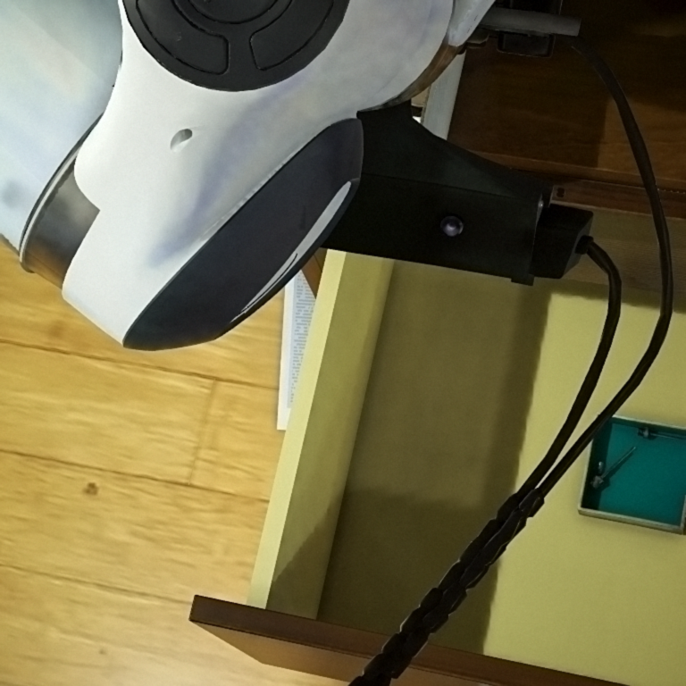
The surface at x=112, y=663 and the surface at x=684, y=263: distance in cm?
The distance is about 120.7 cm.
depth of the surface at x=112, y=663
(Unit: cm)
Its depth is about 194.8 cm.
Is the surface at x=684, y=263 out past 40 cm from the camera? Return a boolean.
true
The surface at x=279, y=635 to the surface at x=295, y=330, how far in cm?
~108.3 cm
How far is the surface at x=79, y=548 to the surface at x=595, y=330 in cm?
Somewhere around 99.0 cm.
